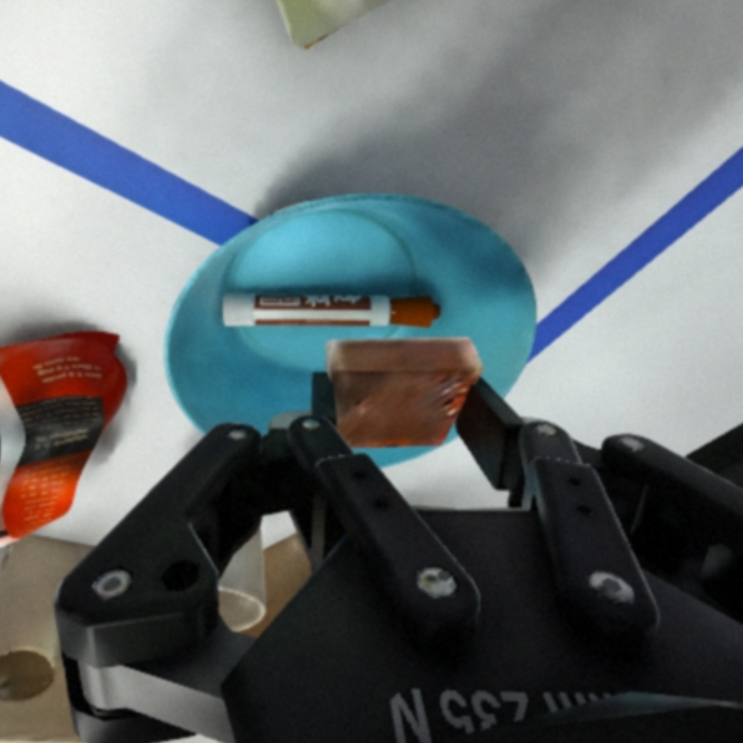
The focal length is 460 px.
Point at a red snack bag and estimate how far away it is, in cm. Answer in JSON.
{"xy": [44, 406], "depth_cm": 26.3}
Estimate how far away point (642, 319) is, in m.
0.311
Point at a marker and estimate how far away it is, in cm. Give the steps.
Location: (325, 312)
Edges: (223, 309), (389, 309)
Size in pixels = 389 - 223 = 166 px
Actual size ≈ 9.1 cm
Depth = focal length × actual size / size in pixels = 460 × 9.1 / 166 = 25.2 cm
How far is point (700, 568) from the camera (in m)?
0.096
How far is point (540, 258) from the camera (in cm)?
27.2
